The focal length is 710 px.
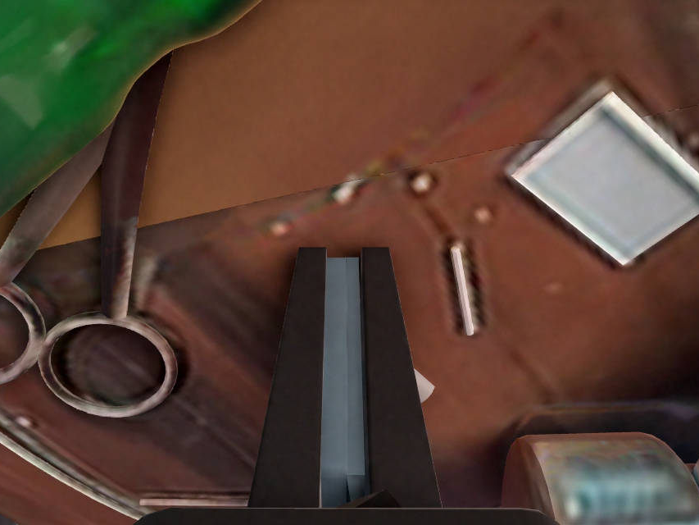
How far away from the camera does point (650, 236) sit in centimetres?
10.6

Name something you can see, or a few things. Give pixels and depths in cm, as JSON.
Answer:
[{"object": "metal scissors", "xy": [119, 179], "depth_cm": 9.6}, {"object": "pale rectangular block", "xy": [653, 186], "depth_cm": 10.0}]

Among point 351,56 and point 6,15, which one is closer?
point 6,15

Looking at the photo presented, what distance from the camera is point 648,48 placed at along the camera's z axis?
0.089m

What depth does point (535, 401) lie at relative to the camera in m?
0.133

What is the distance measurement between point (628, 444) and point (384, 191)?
0.207ft

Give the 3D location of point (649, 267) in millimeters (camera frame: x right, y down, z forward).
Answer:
(48, 1, 113)

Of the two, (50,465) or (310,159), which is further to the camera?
(50,465)

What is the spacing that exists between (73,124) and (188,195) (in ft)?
0.094

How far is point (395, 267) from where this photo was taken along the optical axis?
0.369ft

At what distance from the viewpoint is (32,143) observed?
73mm

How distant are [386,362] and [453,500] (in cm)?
7.8

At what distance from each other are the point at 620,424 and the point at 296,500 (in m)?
0.088

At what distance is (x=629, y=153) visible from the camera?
96 millimetres

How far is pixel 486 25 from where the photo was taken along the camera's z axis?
0.284 feet

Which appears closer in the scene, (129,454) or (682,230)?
(682,230)

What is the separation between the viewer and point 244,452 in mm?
141

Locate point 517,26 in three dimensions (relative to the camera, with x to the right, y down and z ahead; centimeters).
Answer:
(2.1, -2.9, 8.7)
